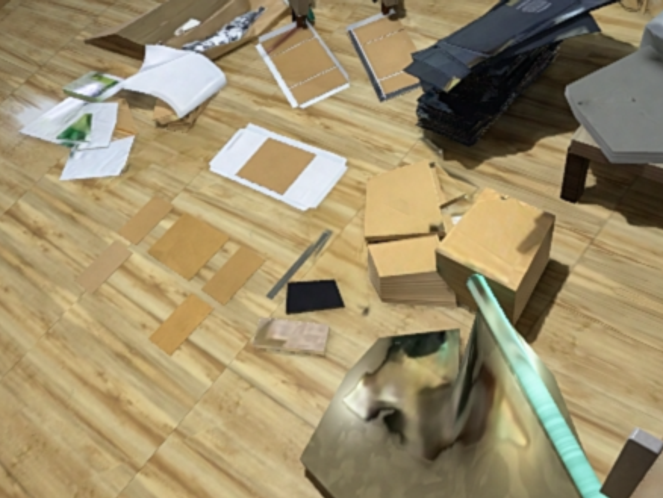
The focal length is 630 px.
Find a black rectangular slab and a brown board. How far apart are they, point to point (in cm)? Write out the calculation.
Black rectangular slab: at (301, 300), depth ≈ 177.8 cm
Brown board: at (174, 335), depth ≈ 185.8 cm
Gap in the image plane ≈ 38.1 cm
Depth gap = 185.8 - 177.8 = 8.0 cm
Distance = √(gap in the image plane² + depth gap²) = √(38.1² + 8.0²) = 38.9 cm
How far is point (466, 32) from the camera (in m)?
1.72
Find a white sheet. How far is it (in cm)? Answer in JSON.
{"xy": [303, 164], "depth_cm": 207.6}
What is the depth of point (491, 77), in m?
1.65
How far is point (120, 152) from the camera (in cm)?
238.6
